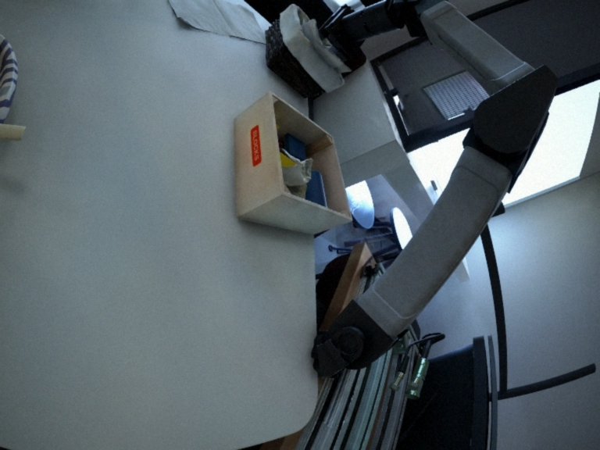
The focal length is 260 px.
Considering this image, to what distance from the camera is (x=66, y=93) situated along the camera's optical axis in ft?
0.43

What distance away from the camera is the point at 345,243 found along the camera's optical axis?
1962 mm

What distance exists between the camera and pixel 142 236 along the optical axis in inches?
6.76

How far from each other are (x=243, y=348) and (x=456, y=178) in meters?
0.25

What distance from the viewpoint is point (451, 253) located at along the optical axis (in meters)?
0.21

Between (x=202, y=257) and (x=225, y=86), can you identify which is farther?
(x=225, y=86)

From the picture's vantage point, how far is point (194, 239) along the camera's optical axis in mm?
209

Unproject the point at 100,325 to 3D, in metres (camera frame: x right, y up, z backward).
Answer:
(-0.132, -0.066, -0.126)

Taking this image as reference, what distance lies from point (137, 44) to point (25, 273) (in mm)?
254

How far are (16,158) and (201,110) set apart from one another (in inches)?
7.86

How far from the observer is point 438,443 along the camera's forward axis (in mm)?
327

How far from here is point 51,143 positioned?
0.397 feet

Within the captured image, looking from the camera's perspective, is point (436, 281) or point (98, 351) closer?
point (98, 351)

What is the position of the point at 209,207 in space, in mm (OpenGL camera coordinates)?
(-85, 16, -232)

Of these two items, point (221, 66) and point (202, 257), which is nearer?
point (202, 257)

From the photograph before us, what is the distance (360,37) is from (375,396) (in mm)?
605

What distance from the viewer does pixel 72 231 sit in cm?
12.7
